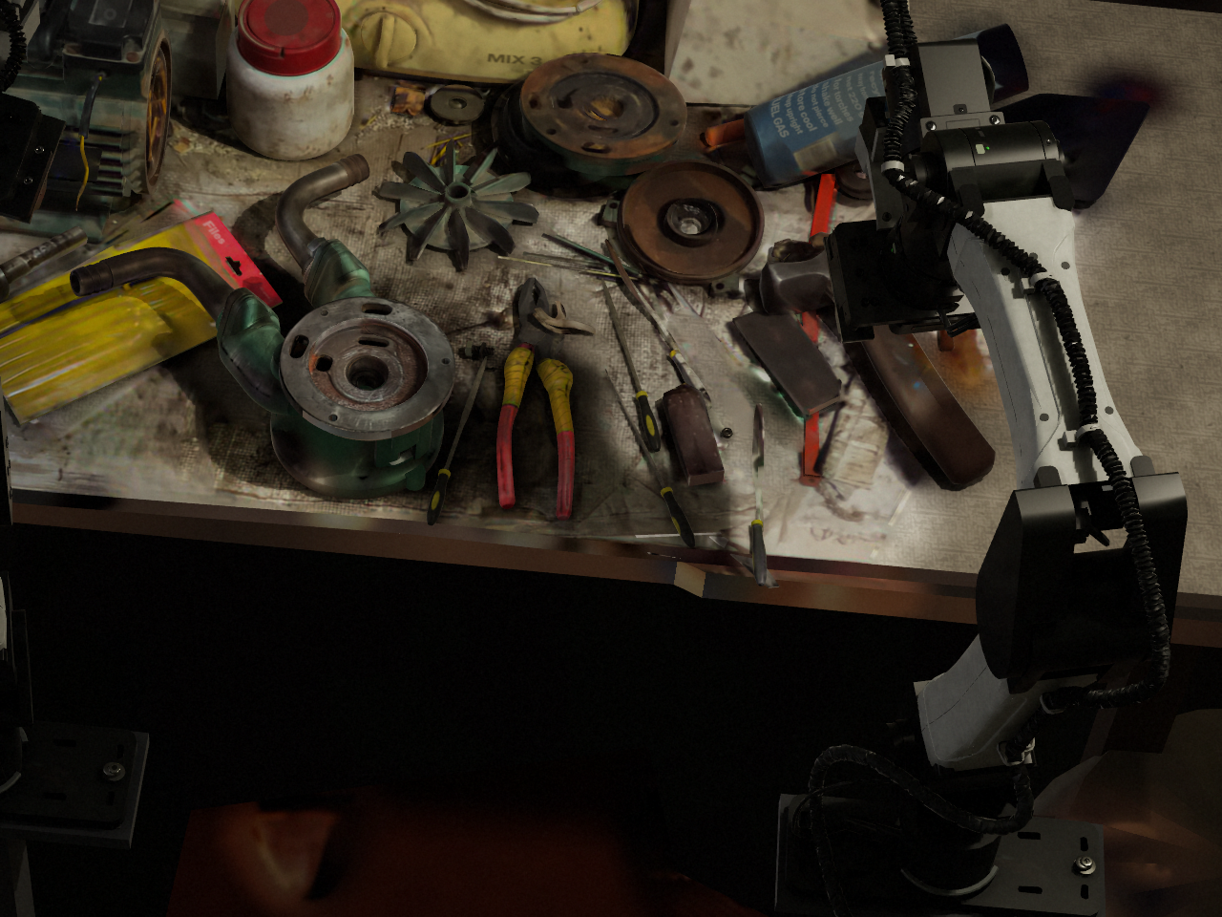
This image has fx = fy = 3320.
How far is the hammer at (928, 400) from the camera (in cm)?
236.2
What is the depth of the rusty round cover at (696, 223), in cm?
245.6
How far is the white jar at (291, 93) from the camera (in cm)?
241.2
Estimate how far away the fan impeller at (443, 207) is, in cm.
249.5
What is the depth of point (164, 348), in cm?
233.0
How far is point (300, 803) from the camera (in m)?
2.48
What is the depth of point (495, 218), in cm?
242.8
